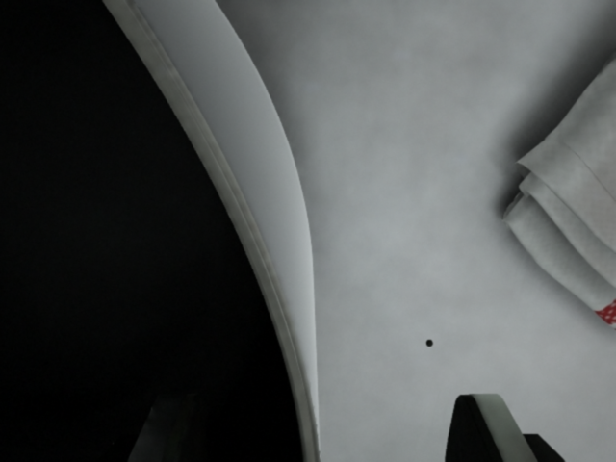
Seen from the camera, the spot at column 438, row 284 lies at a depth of 6.6 inches.
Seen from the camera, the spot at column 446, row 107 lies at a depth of 5.6 inches.
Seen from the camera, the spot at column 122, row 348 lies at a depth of 6.7 inches.
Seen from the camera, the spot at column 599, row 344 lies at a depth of 7.0 inches.
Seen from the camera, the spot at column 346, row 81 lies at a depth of 5.5 inches.
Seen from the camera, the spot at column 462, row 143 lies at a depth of 5.8 inches.
